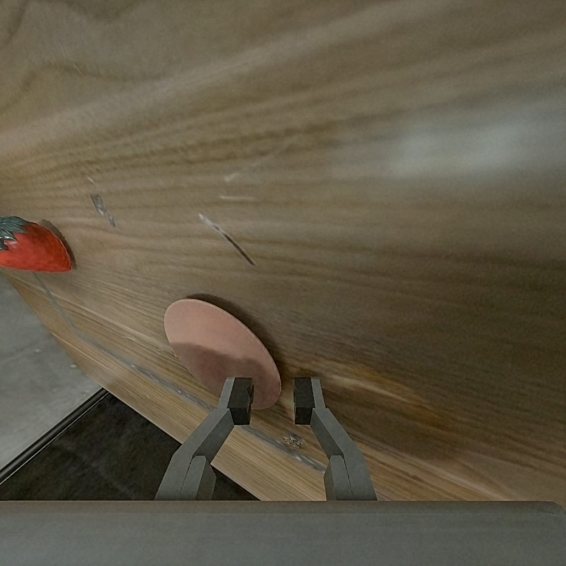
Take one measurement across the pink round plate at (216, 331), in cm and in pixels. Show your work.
True size ≈ 9.7 cm
Edges: (172, 303), (273, 404)
Apparent size = √((273 - 172)² + (404 - 303)²) = 143 px
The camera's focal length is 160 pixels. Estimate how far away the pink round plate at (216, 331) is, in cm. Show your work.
Depth = focal length · true size / apparent size = 160 · 9.7 / 143 = 10.9 cm
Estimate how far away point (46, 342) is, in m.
0.412
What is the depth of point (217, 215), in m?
0.079
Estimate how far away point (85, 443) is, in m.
0.391
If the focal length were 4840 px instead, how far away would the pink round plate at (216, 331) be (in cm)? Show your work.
Depth = focal length · true size / apparent size = 4840 · 9.7 / 143 = 328.3 cm
